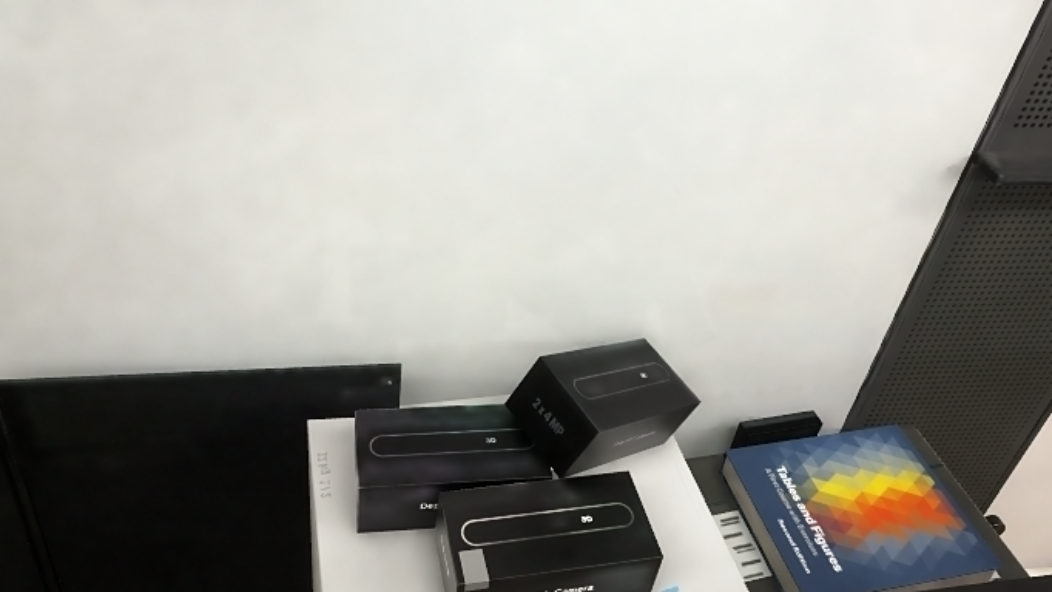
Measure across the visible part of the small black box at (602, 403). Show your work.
Actual span ~ 12.5 cm
Opposite edges: (584, 348), (621, 457)
Span in the image = sqrt((621 - 584)**2 + (457 - 348)**2) = 115 px
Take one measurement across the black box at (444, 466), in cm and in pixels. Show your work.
Actual span ~ 19.7 cm
Opposite edges: (355, 471), (547, 462)
Span in the image = sqrt((547 - 355)**2 + (471 - 462)**2) = 192 px
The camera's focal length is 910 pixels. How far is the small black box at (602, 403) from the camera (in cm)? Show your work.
Depth = focal length * actual span / span in the image = 910 * 12.5 / 115 = 98.9 cm
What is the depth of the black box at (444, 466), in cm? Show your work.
Depth = focal length * actual span / span in the image = 910 * 19.7 / 192 = 93.4 cm
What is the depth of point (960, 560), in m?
1.000
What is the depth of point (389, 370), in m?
1.031
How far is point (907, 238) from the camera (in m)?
1.062
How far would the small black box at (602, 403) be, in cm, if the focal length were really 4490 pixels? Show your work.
Depth = focal length * actual span / span in the image = 4490 * 12.5 / 115 = 488.0 cm
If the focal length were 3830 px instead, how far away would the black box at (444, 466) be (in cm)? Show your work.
Depth = focal length * actual span / span in the image = 3830 * 19.7 / 192 = 393.0 cm
